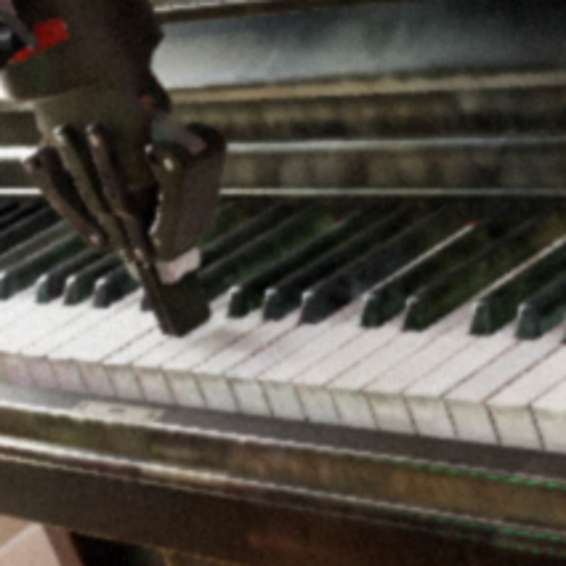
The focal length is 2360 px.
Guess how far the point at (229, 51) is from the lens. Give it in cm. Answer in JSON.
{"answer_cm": 117.9}
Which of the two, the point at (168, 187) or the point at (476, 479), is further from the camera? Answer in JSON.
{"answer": "point at (168, 187)"}
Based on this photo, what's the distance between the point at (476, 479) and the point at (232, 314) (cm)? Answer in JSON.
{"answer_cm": 23.4}
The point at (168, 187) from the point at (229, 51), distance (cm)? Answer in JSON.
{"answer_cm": 18.8}
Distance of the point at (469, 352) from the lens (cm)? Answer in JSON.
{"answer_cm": 93.5}
